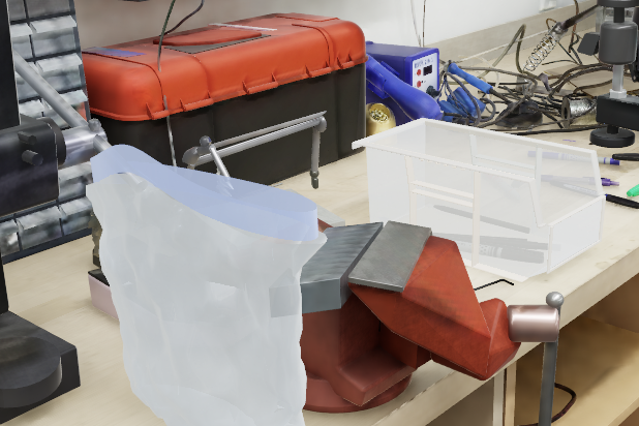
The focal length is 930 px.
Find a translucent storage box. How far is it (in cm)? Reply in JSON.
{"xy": [421, 172], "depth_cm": 112.5}
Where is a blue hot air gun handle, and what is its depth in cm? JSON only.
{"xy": [415, 96], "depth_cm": 152.7}
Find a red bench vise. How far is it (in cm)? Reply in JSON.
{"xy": [352, 299], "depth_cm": 79.7}
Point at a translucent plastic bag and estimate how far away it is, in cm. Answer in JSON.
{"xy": [229, 317], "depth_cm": 70.2}
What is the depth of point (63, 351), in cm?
86.2
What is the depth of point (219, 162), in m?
1.07
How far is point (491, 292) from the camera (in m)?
1.04
